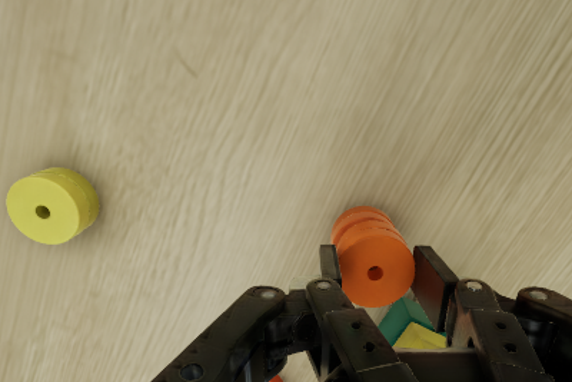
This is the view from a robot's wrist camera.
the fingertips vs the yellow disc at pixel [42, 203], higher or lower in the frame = lower
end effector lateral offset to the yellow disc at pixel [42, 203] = 16.1 cm to the left
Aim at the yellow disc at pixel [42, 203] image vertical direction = up
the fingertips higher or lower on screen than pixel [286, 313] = higher
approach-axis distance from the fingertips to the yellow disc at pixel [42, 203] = 2.6 cm
